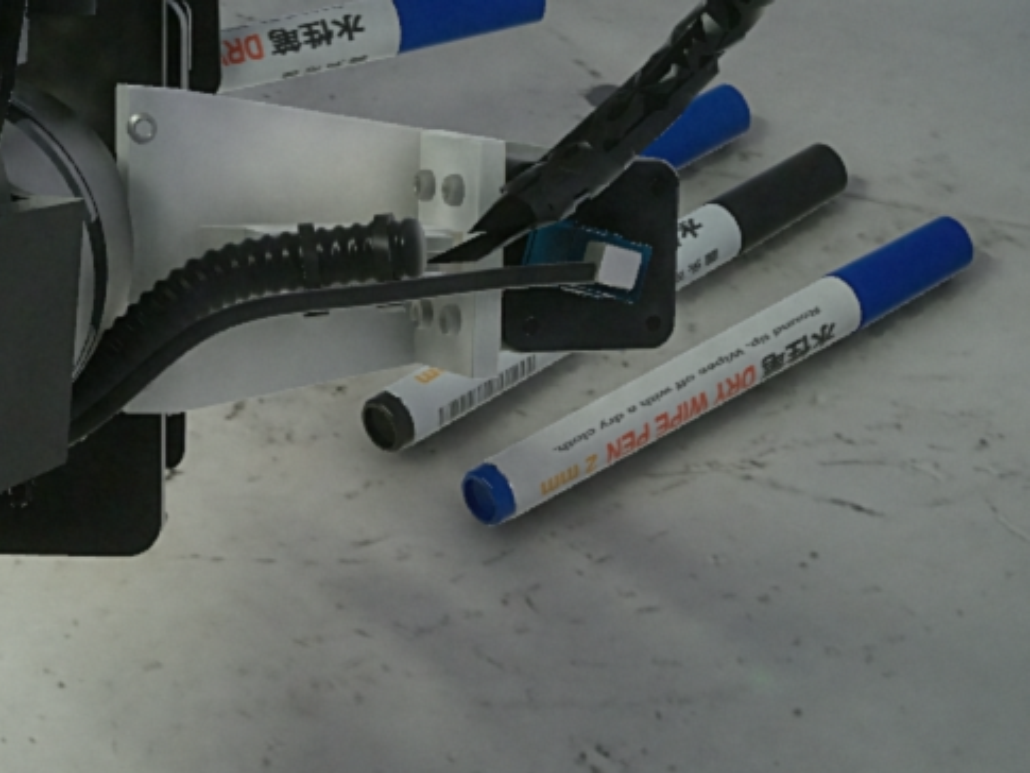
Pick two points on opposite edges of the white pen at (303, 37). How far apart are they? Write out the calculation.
Physical size ≈ 1.3 cm
Endpoints: (298, 12), (311, 74)
Size in the image = √((311 - 298)² + (74 - 12)²) = 63 px
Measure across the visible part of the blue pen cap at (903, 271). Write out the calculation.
Physical size ≈ 1.3 cm
Endpoints: (888, 242), (917, 296)
Size in the image = √((917 - 888)² + (296 - 242)²) = 61 px
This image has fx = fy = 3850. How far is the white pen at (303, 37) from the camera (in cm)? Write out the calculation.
Distance from the camera = focal length × physical size / size in the image = 3850 × 1.3 / 63 = 79.4 cm
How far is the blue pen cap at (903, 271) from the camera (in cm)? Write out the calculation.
Distance from the camera = focal length × physical size / size in the image = 3850 × 1.3 / 61 = 82.0 cm
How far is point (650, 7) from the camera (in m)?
0.93
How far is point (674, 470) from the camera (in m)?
0.80
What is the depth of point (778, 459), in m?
0.80
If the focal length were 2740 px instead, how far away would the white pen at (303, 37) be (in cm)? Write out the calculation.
Distance from the camera = focal length × physical size / size in the image = 2740 × 1.3 / 63 = 56.5 cm
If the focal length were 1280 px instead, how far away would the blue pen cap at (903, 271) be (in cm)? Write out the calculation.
Distance from the camera = focal length × physical size / size in the image = 1280 × 1.3 / 61 = 27.3 cm
